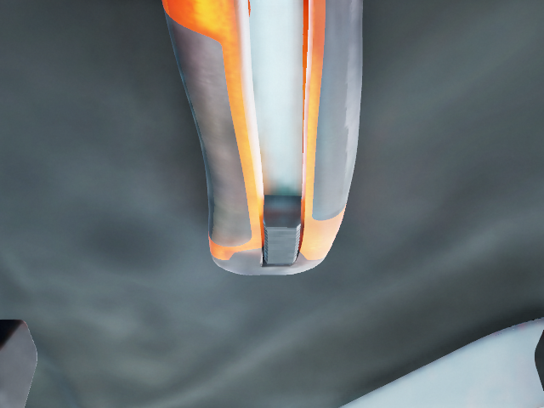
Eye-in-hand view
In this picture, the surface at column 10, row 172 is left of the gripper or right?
left
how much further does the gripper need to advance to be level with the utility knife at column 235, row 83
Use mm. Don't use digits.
twenty-eight millimetres
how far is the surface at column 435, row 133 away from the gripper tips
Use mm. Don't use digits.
ninety millimetres
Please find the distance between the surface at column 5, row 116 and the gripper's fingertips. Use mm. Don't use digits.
one hundred nine millimetres
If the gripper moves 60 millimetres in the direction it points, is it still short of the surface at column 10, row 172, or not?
yes
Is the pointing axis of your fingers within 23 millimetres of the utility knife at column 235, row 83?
no
